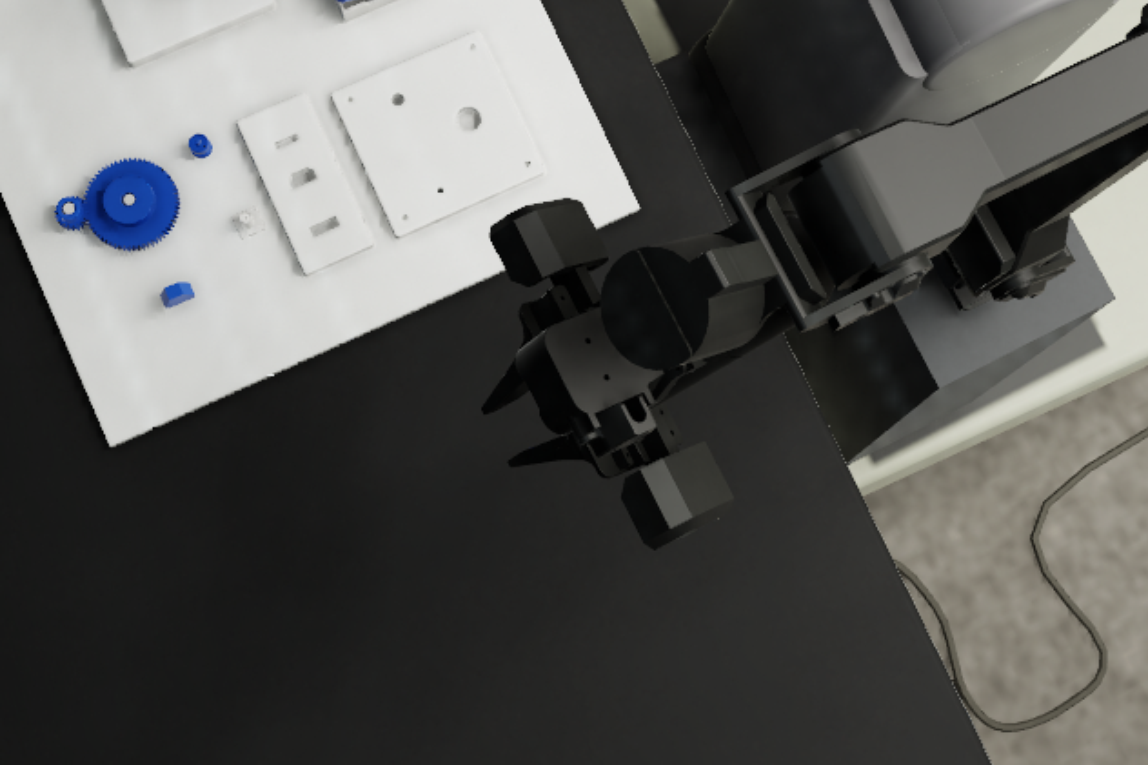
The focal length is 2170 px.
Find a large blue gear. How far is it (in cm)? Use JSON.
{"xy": [120, 177], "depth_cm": 143.8}
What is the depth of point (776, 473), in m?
1.454
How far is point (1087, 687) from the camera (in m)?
2.242
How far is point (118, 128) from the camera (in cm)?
146.5
